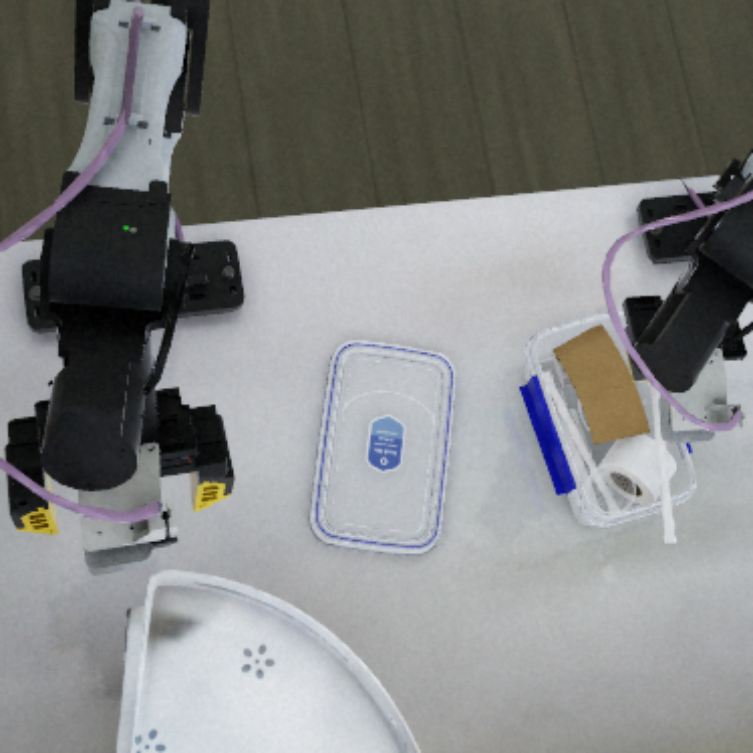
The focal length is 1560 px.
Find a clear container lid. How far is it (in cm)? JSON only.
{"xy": [387, 480], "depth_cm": 147.8}
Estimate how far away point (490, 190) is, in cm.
252.3
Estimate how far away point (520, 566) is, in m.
1.491
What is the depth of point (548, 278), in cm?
160.7
